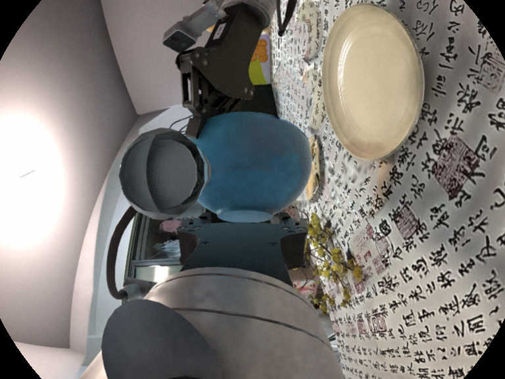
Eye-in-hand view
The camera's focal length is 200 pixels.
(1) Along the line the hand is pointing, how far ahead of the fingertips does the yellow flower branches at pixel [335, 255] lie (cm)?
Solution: About 10.7 centimeters.
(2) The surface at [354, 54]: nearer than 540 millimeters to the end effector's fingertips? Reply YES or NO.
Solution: YES.
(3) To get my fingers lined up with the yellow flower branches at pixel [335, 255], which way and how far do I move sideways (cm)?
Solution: Just about 15.4 centimeters right.
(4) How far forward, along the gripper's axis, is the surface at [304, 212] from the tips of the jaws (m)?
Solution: Close to 0.374 meters.
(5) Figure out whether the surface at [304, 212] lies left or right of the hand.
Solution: Right, no doubt.
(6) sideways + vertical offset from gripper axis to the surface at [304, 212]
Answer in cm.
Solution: It's 16.3 centimeters right and 7.3 centimeters down in the gripper's frame.
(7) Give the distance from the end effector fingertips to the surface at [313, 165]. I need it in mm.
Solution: 276 millimeters from the fingertips.
